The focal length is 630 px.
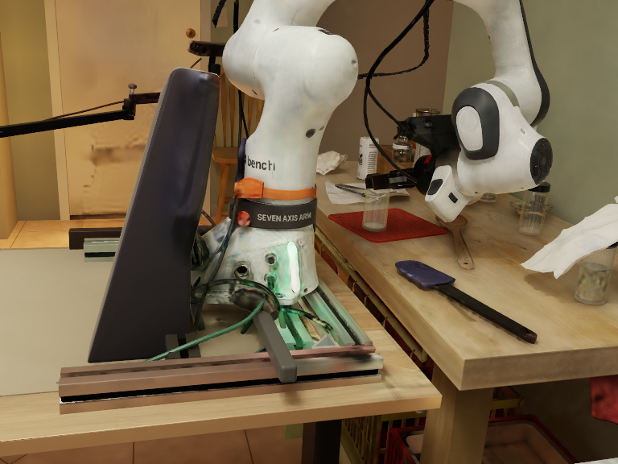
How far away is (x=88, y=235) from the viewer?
1192 millimetres

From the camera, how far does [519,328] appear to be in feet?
2.768

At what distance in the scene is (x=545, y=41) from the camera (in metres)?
1.459

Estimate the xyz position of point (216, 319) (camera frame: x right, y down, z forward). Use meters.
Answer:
(-0.141, 0.132, 0.947)

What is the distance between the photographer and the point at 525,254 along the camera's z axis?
117.0cm

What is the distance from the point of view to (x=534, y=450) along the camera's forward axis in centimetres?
131.6

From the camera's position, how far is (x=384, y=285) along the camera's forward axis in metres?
1.035

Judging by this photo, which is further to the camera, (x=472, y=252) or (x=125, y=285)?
(x=472, y=252)

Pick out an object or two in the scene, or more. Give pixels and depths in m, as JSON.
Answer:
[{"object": "red crate", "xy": [394, 439], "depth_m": 1.275}, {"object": "jar", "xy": [372, 211], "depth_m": 1.211}, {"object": "wooden spoon", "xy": [463, 248], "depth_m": 1.167}, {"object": "red trivet mat", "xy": [406, 221], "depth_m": 1.326}, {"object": "white cloth", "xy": [591, 235], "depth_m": 0.931}, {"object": "crumpled tissue", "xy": [335, 159], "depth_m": 1.731}]

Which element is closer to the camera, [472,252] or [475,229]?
[472,252]

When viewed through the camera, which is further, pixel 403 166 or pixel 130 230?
pixel 403 166

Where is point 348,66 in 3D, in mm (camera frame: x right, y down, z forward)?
(52, -214, 812)

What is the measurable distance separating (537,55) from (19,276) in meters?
1.224

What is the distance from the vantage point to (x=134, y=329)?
2.628 ft

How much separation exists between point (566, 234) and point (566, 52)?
0.558 metres

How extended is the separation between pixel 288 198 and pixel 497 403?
761 millimetres

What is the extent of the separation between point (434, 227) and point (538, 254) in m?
0.302

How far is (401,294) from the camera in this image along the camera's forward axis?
96.7 cm
